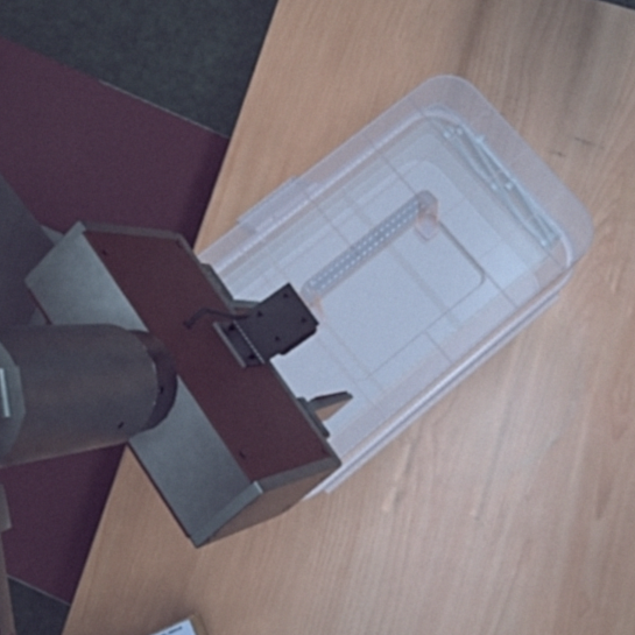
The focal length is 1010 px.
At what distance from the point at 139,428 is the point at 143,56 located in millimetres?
1301

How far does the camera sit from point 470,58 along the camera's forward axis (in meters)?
0.961

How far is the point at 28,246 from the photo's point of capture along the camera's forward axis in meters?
1.082

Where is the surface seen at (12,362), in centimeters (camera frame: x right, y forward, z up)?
(-10.6, 35.1, -1.6)

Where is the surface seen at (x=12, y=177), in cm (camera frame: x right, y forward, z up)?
(-37.1, 123.5, 17.0)

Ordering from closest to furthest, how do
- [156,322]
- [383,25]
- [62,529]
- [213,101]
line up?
[156,322] → [383,25] → [62,529] → [213,101]

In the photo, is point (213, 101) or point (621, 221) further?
point (213, 101)

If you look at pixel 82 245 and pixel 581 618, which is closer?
pixel 82 245

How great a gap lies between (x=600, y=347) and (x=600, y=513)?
14.6 cm

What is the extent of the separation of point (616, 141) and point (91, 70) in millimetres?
953

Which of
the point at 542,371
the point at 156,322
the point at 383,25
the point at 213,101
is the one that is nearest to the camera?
the point at 156,322

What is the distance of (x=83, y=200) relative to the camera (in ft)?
4.035

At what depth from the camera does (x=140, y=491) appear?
0.861 meters

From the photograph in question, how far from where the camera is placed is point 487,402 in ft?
2.905

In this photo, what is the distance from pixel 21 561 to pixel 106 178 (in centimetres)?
46.0

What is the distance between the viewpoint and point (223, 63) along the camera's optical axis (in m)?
1.619

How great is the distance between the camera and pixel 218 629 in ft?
2.744

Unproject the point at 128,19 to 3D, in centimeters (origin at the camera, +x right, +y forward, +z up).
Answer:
(-30.4, 163.5, 48.1)

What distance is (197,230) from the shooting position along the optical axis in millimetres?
1225

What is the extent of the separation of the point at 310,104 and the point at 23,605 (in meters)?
0.870

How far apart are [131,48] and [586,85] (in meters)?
0.891

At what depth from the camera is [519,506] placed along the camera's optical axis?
86.5cm
